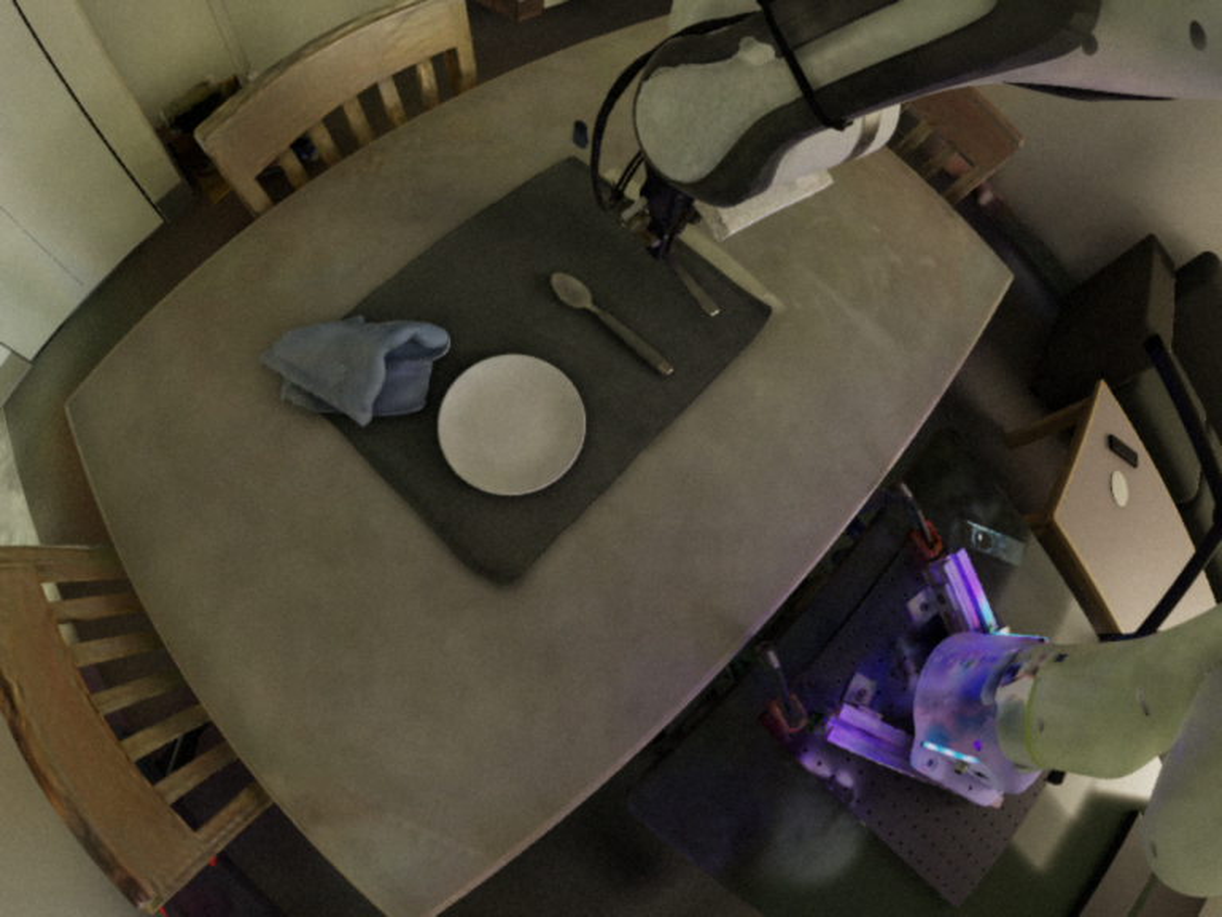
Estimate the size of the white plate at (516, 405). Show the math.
Physical size ≈ 14.1 cm
Edges: (437, 425), (585, 425)
Apparent size = 585 − 437 = 148 px
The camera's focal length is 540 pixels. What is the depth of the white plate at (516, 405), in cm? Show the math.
Distance = focal length × physical size / apparent size = 540 × 14.1 / 148 = 51.4 cm
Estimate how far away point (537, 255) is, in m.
0.57
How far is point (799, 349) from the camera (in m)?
0.58
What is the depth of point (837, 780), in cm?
47.5
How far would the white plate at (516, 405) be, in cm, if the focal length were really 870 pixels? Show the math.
Distance = focal length × physical size / apparent size = 870 × 14.1 / 148 = 82.9 cm
